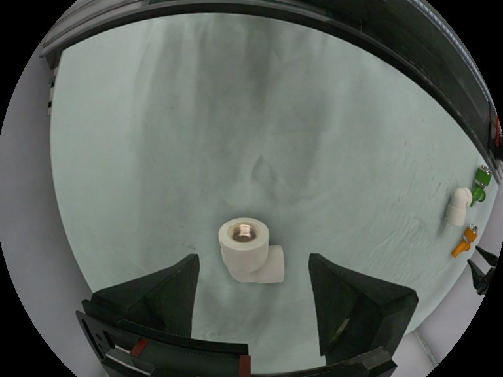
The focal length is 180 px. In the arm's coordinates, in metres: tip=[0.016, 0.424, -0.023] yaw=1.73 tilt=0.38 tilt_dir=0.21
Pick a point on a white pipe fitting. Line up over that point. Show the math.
White pipe fitting: pixel (261, 262)
Spot straight below the gripper: (254, 268)
Offset right in the picture ≈ 0.005 m
Offset up in the picture ≈ 0.002 m
Picture right, in the arm's axes = (cos(yaw), sin(yaw)) = (cos(1.73), sin(1.73)) = (-0.159, 0.987)
Picture up, in the arm's axes = (-sin(yaw), cos(yaw)) = (-0.987, -0.159)
Move = offset right × picture right + offset up × picture up = 0.005 × (-0.159, 0.987) + 0.002 × (-0.987, -0.159) = (-0.003, 0.005) m
New position = tip + move = (0.016, 0.424) + (-0.003, 0.005) = (0.013, 0.429) m
Length of the move = √((-0.003)² + 0.005²) = 0.006 m
Lined up already (within 0.02 m)? 0.006 < 0.02, so yes
